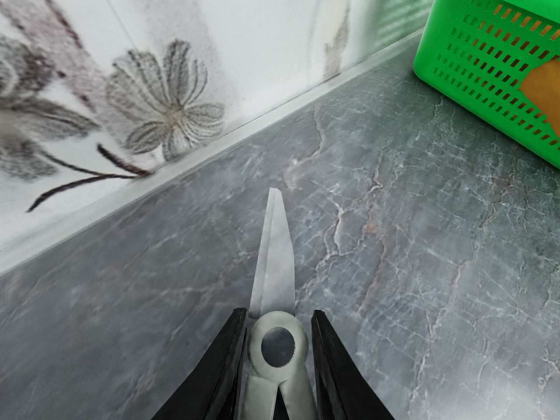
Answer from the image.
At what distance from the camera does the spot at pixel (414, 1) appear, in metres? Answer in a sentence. The range from the camera to the spot at pixel (414, 1) is 0.287 metres.
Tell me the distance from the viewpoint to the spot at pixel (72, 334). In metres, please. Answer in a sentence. The spot at pixel (72, 334) appears at a camera distance of 0.137 metres.
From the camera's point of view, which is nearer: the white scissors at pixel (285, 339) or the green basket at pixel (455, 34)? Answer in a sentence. Of the green basket at pixel (455, 34) and the white scissors at pixel (285, 339), the one nearer the lens is the white scissors.
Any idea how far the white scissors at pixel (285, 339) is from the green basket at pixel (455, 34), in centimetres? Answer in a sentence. A string stretched from the white scissors at pixel (285, 339) to the green basket at pixel (455, 34) would measure 29.8 centimetres.
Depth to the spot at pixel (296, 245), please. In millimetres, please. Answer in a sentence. The camera sees the spot at pixel (296, 245) at a depth of 163 millimetres.
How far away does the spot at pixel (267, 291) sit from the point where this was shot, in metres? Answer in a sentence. The spot at pixel (267, 291) is at a depth of 0.099 metres.
